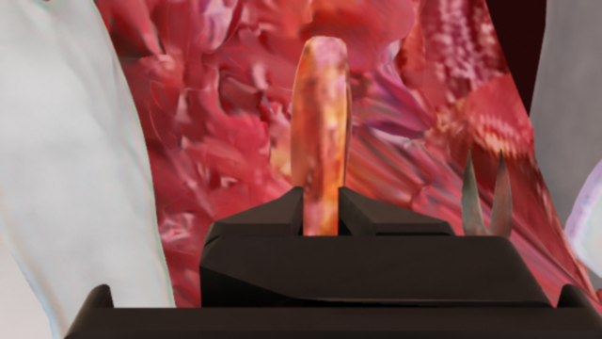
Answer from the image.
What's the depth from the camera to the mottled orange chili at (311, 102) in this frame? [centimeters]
17.8 cm

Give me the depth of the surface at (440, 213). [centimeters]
29.3 cm

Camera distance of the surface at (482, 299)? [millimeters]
95 mm

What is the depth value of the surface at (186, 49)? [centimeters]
32.3 cm

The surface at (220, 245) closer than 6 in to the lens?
yes

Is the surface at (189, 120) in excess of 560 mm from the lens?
no

